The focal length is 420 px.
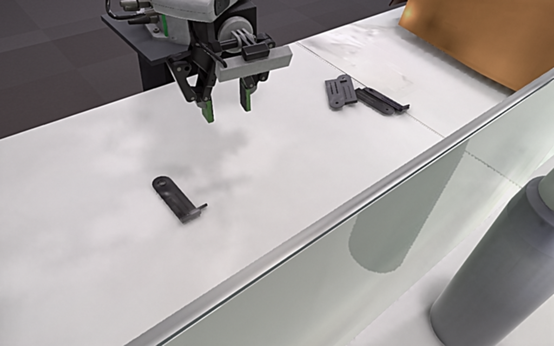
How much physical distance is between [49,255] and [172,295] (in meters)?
0.170

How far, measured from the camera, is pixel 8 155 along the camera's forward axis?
646 mm

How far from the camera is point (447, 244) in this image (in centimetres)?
51.7

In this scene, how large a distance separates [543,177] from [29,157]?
0.682 metres

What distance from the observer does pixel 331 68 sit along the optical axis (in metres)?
0.921

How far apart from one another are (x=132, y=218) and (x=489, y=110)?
1.535ft

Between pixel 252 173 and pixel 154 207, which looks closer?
pixel 154 207

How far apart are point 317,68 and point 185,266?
21.94 inches

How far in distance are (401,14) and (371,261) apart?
1.033 m

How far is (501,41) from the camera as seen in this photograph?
880 millimetres

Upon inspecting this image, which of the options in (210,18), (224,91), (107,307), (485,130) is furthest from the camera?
(224,91)

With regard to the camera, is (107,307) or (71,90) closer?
(107,307)

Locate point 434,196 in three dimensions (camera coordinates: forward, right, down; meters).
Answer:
(0.313, 0.119, 0.018)

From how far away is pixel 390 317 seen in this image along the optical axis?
0.513 metres

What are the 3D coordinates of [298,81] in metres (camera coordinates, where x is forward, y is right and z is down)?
(0.872, 0.046, -0.192)

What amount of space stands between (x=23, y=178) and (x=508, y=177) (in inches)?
26.28

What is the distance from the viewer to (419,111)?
83.4cm

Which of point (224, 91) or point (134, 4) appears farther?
point (134, 4)

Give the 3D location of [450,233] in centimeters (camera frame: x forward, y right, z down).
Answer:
(47.8, 19.9, 7.0)

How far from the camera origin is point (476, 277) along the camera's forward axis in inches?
16.43

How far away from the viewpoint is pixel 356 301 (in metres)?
0.360

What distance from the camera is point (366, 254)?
28.4 centimetres

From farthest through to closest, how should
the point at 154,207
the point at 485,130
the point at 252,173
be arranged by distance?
the point at 252,173
the point at 154,207
the point at 485,130
